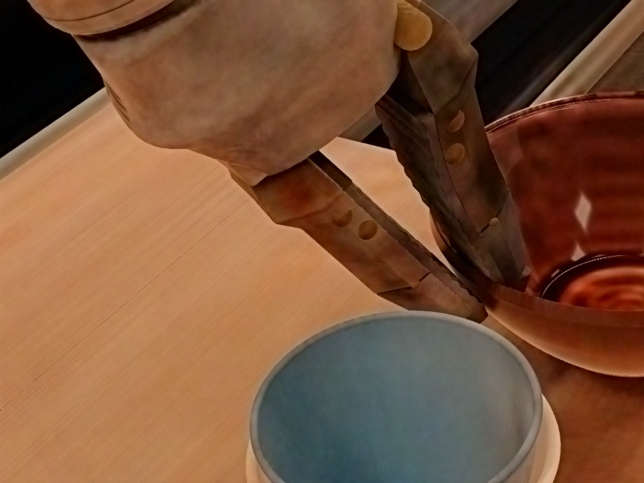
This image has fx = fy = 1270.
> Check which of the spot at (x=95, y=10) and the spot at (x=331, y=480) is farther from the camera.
the spot at (x=331, y=480)
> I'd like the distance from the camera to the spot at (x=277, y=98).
~0.344 metres
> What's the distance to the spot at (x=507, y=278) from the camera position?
~0.429 metres
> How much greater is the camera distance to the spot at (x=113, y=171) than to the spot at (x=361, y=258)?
~0.285 metres
